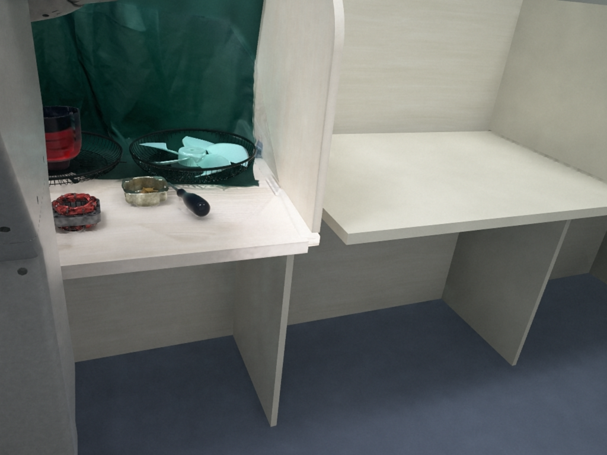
- how far is it pixel <51, 31> to pixel <234, 319>
Give it in cm. Roughly is fine. Number only.
= 104
- how far is it the black fan guard at <188, 169> to the black screwdriver at <189, 198>
Give it in cm. Roughly is fine. Number only.
= 11
- how far is it the mint green fan blade at <235, 153> to the stator at <81, 218>
Give it in cm. Roughly is fine. Number only.
= 46
